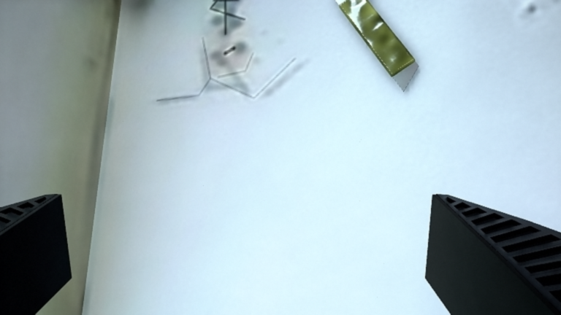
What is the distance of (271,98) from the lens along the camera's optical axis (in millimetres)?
318

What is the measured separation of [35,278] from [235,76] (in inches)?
9.61

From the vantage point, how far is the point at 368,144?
28.0cm

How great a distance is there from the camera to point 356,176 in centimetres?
27.8

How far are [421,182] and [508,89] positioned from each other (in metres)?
0.074

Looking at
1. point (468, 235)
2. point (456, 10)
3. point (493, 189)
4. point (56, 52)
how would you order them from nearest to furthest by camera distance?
point (468, 235), point (493, 189), point (456, 10), point (56, 52)

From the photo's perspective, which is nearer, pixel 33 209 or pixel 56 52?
pixel 33 209

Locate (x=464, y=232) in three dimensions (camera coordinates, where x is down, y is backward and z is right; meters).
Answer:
(0.018, -0.105, 0.045)

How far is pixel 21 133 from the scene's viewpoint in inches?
12.08

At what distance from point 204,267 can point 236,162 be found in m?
0.077

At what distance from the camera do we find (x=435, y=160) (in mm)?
261

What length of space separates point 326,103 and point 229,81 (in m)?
0.084

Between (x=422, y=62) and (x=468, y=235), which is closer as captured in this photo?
(x=468, y=235)

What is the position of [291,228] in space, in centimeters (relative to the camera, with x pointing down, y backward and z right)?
(4.7, -28.7, 0.7)

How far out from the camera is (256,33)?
339 mm

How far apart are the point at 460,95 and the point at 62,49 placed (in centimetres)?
29.9

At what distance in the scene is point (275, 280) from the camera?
282 mm

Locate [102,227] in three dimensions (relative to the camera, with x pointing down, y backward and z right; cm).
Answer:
(5.7, -35.3, -14.5)

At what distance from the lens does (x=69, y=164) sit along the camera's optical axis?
341 millimetres

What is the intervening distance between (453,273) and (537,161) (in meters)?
0.162

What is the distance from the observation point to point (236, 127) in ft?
1.065

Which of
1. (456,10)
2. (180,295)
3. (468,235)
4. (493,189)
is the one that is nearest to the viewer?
(468,235)

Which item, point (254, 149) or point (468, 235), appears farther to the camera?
point (254, 149)
